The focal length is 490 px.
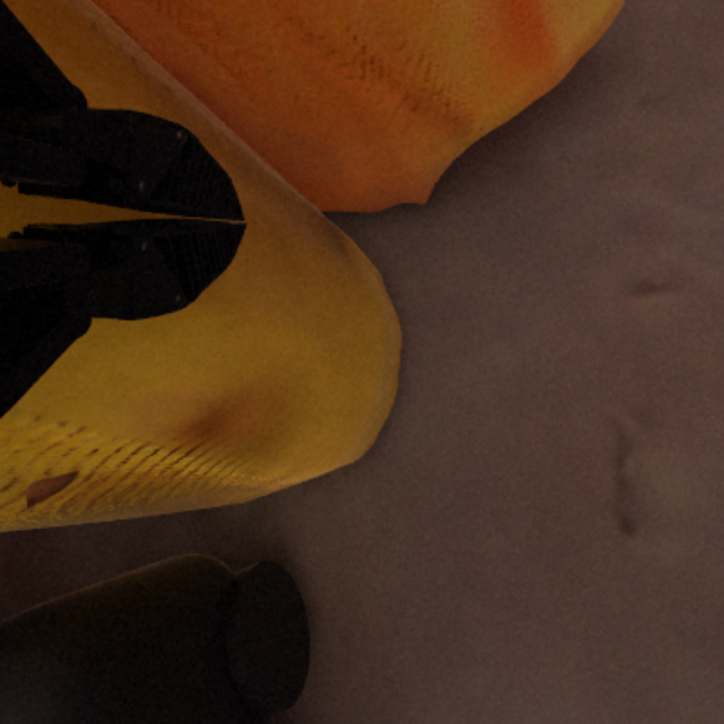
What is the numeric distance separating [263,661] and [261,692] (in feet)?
0.059

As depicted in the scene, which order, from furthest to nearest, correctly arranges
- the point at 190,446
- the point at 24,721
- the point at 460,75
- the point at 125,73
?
the point at 460,75
the point at 24,721
the point at 190,446
the point at 125,73

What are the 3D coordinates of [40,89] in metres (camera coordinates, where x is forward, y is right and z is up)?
(0.094, -0.062, 0.054)

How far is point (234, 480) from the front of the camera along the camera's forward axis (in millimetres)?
336

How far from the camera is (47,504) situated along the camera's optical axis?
23.7 centimetres

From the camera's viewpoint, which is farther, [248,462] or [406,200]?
[406,200]

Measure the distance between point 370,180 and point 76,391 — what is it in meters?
0.338

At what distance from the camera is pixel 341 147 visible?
0.391 meters

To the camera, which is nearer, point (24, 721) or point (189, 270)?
point (189, 270)

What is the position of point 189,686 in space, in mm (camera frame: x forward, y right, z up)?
(360, -103, -193)

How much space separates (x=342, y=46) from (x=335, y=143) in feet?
0.325

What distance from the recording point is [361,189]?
18.22 inches

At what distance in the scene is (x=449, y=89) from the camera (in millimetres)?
345

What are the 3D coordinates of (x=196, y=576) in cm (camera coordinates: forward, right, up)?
(41.1, -11.8, -14.9)

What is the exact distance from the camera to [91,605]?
13.34 inches

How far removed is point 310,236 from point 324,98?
110 mm

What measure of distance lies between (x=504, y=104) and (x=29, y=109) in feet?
1.231

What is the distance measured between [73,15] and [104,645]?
317 mm

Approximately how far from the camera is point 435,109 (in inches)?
14.12

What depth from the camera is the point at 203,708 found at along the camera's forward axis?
36.4 cm

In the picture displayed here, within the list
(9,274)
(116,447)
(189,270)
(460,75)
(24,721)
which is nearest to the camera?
(9,274)

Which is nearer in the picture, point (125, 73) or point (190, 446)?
point (125, 73)

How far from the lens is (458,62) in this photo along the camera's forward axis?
0.325 meters
